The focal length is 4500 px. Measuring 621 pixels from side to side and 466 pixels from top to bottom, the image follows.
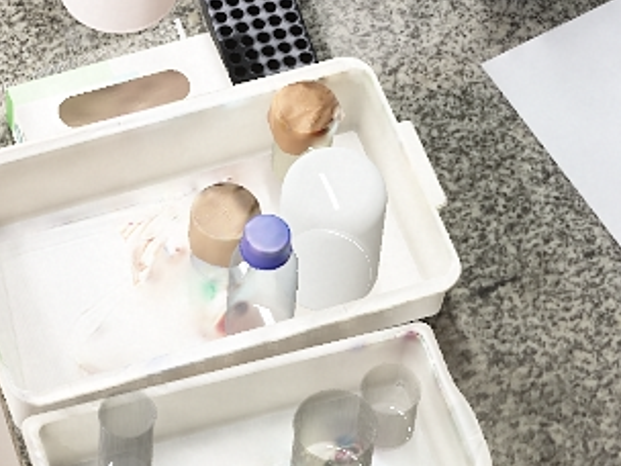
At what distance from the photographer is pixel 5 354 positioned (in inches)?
174.60

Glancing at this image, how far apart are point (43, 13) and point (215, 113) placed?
262 mm

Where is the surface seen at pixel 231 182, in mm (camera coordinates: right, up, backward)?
(-78, 50, -4454)

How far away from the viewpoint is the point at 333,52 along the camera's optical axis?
4.664 metres

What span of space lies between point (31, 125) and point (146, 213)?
14.5 centimetres

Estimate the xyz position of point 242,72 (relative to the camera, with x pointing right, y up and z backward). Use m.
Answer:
(-0.070, 0.165, -4.627)

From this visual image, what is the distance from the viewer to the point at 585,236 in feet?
14.948

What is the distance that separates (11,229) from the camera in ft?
14.816

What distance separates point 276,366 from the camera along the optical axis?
4367 mm

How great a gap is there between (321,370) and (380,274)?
6.34 inches

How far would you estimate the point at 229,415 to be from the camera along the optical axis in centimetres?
439.9

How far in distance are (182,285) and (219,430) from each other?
0.172 metres

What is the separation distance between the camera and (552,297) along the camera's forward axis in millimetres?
4513

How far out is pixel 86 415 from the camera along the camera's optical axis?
4.328 metres

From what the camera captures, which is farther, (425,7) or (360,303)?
(425,7)
